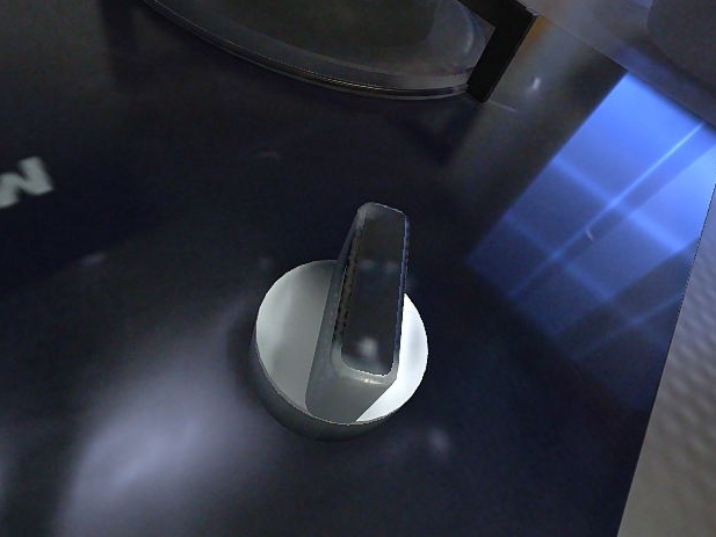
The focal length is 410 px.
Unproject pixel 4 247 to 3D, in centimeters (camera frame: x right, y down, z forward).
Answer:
(-7.7, -0.5, 8.9)

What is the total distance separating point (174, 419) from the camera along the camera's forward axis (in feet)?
0.261

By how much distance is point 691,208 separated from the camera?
7.55 inches

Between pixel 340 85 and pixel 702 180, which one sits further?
pixel 702 180

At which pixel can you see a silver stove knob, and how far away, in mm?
(344, 361), 59 mm

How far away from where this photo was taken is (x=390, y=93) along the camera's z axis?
0.167 metres

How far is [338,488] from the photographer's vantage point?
8.1cm

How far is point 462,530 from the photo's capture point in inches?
3.26

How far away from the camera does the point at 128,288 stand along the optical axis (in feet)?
0.301

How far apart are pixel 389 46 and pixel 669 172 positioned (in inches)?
6.09

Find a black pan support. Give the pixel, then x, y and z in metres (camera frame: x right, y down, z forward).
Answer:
(511,26), at (0.062, -0.098, 0.165)

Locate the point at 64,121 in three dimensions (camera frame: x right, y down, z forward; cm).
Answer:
(-8.1, -4.1, 11.4)

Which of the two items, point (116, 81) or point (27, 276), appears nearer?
point (27, 276)

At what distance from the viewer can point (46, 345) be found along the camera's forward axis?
0.264 ft

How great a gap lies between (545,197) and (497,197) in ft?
0.080

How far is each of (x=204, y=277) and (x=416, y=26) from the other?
0.550ft

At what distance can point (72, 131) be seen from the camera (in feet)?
0.369

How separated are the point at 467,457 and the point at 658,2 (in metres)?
0.433

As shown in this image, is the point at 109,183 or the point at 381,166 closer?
the point at 109,183
